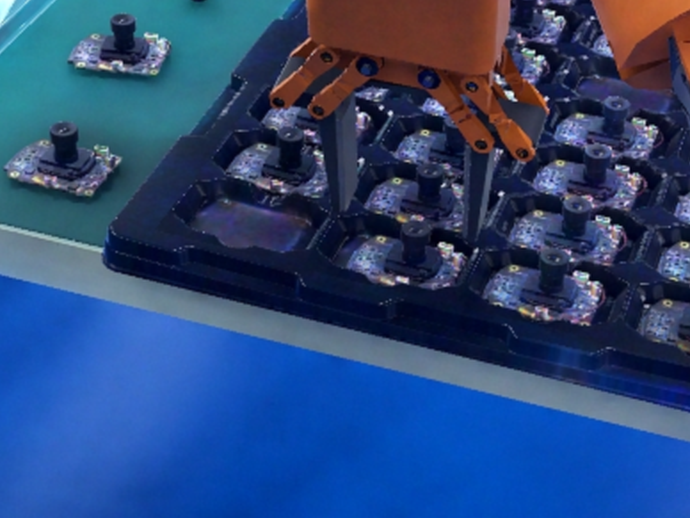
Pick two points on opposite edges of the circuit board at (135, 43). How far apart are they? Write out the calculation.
Actual span ≈ 5.4 cm
Opposite edges: (82, 39), (170, 47)
Span in the image = √((170 − 82)² + (47 − 39)²) = 88 px
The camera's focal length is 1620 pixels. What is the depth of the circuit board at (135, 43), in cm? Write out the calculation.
Depth = focal length × actual span / span in the image = 1620 × 5.4 / 88 = 99.4 cm
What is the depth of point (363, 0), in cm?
68.1
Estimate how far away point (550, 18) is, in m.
1.013
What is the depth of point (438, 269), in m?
0.804
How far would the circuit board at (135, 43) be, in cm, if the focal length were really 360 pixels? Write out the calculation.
Depth = focal length × actual span / span in the image = 360 × 5.4 / 88 = 22.1 cm
